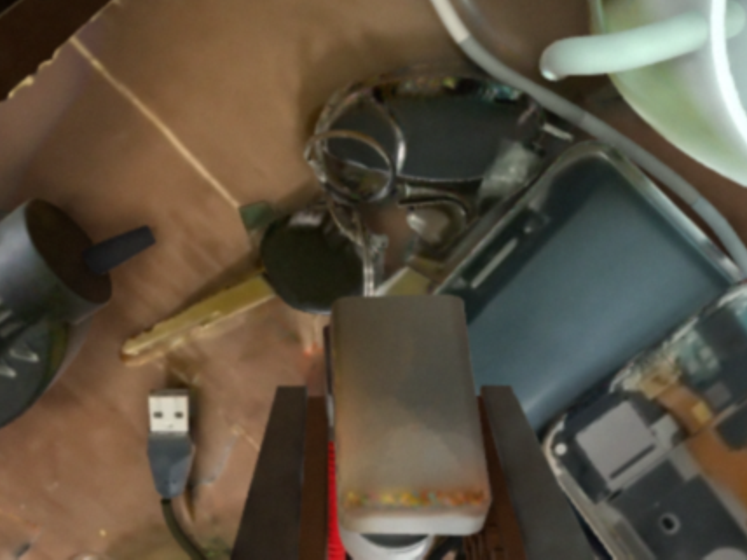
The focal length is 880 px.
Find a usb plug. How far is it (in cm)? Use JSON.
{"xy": [175, 471], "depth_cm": 27.2}
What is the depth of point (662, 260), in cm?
24.1
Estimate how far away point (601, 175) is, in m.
0.236
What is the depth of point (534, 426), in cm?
24.7
